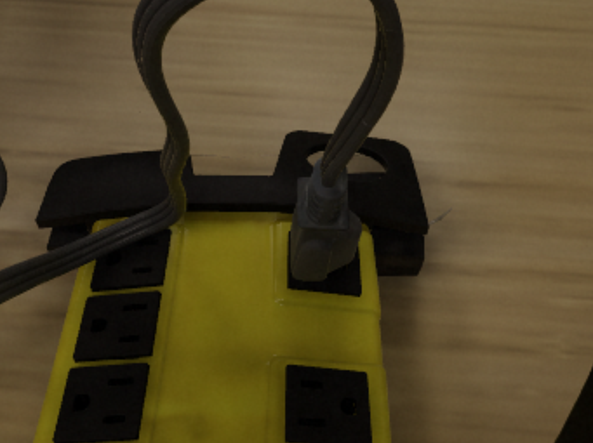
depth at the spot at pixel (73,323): 24.7 centimetres.
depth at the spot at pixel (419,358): 28.3 centimetres.
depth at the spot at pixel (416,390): 27.5 centimetres.
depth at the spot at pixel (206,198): 27.1 centimetres.
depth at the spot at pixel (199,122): 37.1 centimetres.
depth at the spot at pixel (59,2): 44.1 centimetres.
